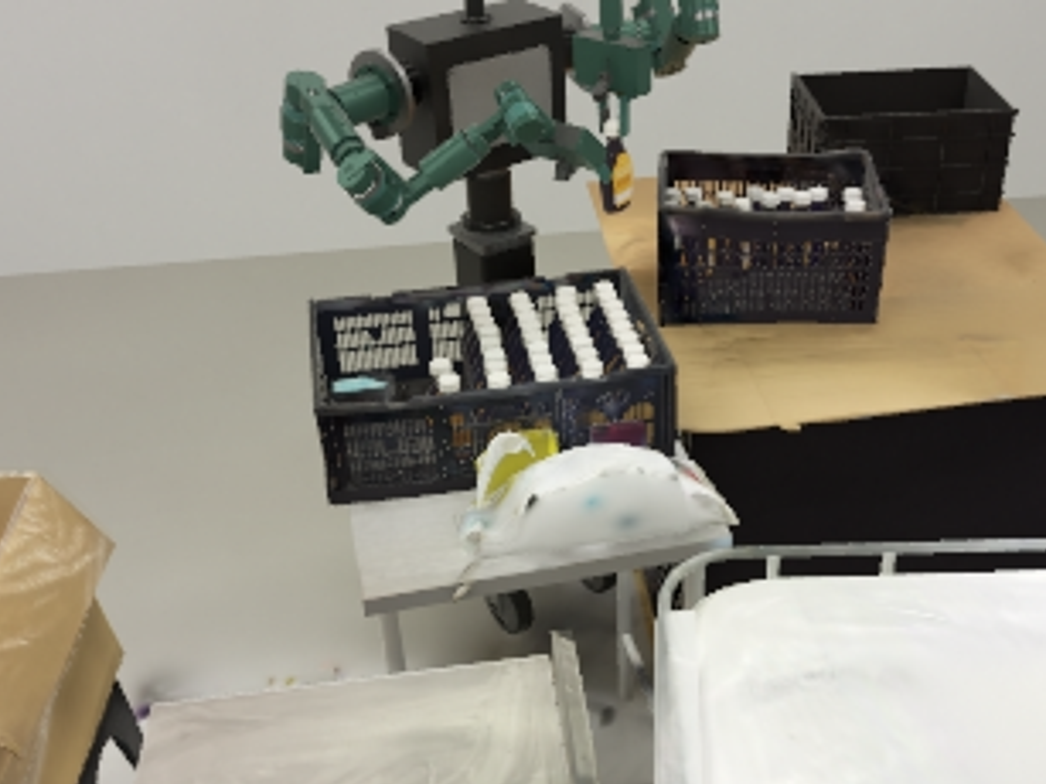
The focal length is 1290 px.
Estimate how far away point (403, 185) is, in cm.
216.9
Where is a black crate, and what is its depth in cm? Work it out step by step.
Location: (424, 468)
Edges: (314, 404), (673, 364)
Size in the image = √((673 − 314)² + (404 − 364)²) = 361 px
Physical size ≈ 68.4 cm
Distance = focal length × physical size ÷ size in the image = 1290 × 68.4 ÷ 361 = 244.4 cm
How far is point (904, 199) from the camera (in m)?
3.120
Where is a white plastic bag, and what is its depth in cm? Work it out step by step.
Location: (621, 475)
Edges: (586, 446), (598, 544)
Size in the image = √((598 − 586)² + (544 − 446)²) = 99 px
Physical size ≈ 16.4 cm
Distance = focal length × physical size ÷ size in the image = 1290 × 16.4 ÷ 99 = 213.7 cm
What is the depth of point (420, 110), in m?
2.589
